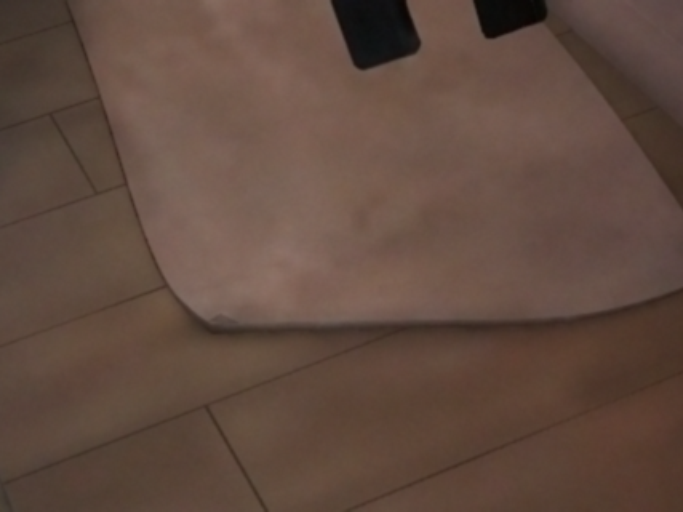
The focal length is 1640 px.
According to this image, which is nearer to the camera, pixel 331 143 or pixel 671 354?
pixel 671 354

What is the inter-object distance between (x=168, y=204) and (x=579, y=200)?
474 millimetres

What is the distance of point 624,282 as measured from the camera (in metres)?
1.728

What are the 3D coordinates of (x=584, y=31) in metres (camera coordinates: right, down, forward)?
(0.310, -0.286, 2.096)

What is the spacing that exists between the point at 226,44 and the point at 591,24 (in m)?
0.475

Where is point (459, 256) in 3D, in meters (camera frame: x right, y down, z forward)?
(0.128, 0.001, 1.781)

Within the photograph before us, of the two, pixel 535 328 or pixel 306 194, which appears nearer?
pixel 535 328

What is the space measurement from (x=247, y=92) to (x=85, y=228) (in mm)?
301

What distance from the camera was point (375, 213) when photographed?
1856mm

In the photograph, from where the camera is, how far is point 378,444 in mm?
1598

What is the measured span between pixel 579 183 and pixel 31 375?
0.648m

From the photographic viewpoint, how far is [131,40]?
86.24 inches

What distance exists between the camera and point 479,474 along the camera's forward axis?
5.104 feet

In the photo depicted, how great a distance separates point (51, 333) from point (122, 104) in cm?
41.6

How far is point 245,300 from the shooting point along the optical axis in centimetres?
175.1

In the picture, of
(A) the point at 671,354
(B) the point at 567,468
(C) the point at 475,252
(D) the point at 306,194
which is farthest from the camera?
(D) the point at 306,194

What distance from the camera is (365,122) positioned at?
199.8 centimetres

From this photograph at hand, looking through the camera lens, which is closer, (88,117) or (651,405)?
(651,405)

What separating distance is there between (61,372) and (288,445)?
0.274 m

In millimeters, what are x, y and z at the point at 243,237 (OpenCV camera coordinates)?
(-110, -21, 1849)

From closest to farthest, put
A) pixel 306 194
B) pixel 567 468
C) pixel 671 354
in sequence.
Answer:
pixel 567 468
pixel 671 354
pixel 306 194

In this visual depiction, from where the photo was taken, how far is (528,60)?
2067 millimetres

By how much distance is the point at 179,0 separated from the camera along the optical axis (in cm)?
225.8
